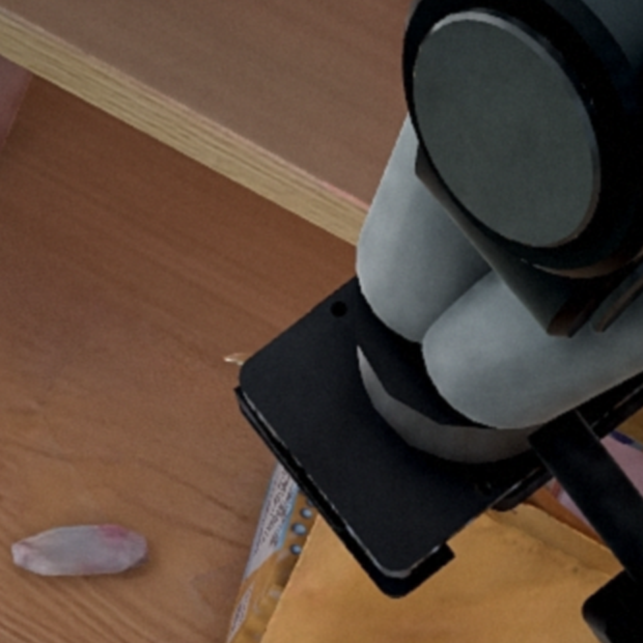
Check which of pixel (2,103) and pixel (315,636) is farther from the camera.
Pixel (2,103).
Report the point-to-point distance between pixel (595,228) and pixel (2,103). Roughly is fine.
Approximately 62 cm.
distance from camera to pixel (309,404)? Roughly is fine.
Approximately 62 cm.
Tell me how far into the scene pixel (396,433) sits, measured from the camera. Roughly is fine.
Approximately 62 cm.
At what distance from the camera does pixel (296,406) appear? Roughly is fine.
Approximately 62 cm.
